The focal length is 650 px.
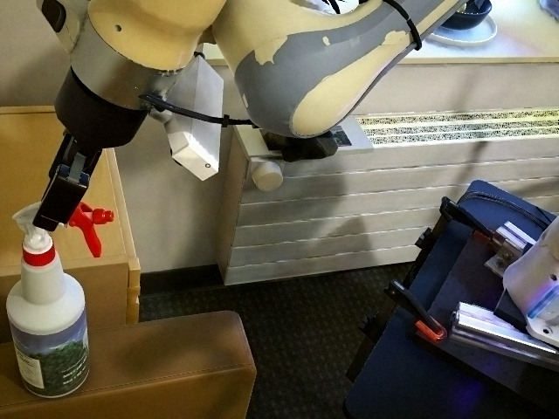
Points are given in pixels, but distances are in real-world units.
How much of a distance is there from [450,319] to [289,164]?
601 millimetres

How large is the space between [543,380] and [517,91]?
0.989 metres

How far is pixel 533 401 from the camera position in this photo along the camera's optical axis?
2.902ft

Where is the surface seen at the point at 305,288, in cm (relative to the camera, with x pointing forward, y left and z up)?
(195.7, -7.8, -23.8)

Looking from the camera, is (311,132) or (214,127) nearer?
(311,132)

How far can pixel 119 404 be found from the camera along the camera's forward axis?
875 mm

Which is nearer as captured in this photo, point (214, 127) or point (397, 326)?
point (214, 127)

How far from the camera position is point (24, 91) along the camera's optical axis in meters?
1.268

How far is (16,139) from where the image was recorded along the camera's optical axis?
1.109 metres

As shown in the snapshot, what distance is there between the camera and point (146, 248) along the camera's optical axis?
5.549ft

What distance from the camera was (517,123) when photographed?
66.63 inches

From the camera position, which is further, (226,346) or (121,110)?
(226,346)

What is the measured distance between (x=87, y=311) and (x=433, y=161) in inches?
36.86

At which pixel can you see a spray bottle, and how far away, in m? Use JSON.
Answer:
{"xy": [53, 302], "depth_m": 0.723}

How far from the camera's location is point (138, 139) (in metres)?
1.434

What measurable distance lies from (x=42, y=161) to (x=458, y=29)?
1024 millimetres

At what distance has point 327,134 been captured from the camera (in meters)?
1.433

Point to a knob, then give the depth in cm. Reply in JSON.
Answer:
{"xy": [261, 174], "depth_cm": 138.5}

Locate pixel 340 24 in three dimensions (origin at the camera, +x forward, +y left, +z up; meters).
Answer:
(0.470, -0.044, 0.134)
